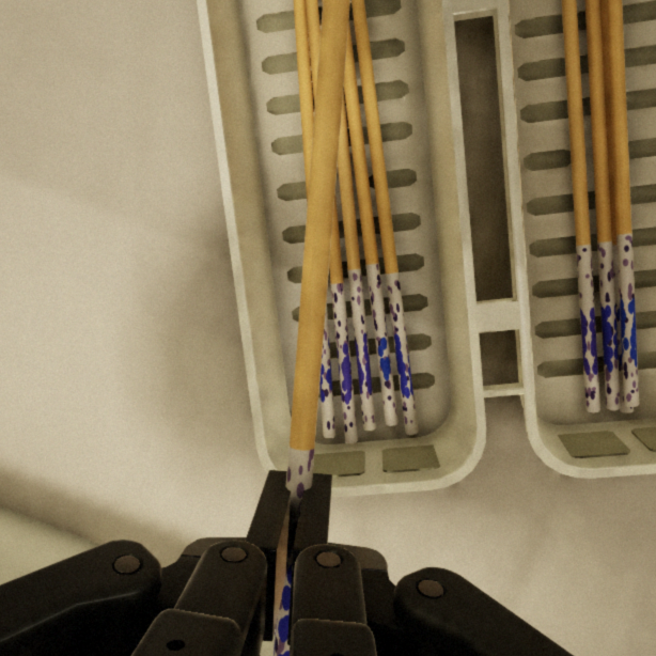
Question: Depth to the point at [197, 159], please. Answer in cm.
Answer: 29.5 cm

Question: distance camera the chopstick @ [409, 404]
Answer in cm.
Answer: 29.4 cm

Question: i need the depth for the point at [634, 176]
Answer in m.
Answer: 0.277 m

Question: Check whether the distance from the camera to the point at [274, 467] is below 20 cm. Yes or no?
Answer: no

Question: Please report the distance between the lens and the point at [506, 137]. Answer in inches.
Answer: 9.4 in

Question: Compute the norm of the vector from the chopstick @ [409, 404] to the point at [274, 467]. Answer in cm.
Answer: 7.2 cm

